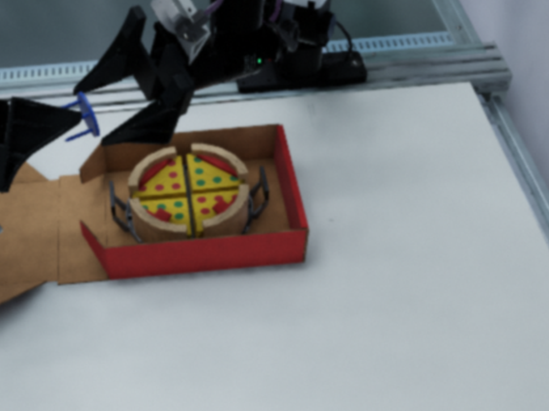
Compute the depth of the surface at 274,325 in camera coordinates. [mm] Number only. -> 964
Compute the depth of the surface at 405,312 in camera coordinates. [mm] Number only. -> 987
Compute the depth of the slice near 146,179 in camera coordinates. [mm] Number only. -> 1057
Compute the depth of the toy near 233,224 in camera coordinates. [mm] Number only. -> 1022
